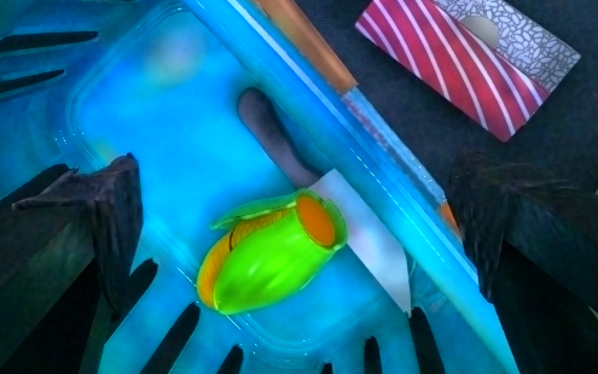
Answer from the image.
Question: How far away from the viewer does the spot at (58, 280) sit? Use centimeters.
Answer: 10.2

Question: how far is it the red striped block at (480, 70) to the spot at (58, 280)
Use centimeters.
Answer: 20.8

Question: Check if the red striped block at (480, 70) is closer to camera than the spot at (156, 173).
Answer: yes

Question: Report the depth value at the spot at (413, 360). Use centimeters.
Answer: 31.1

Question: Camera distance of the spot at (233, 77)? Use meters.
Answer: 0.319

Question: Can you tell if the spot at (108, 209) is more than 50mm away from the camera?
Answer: yes

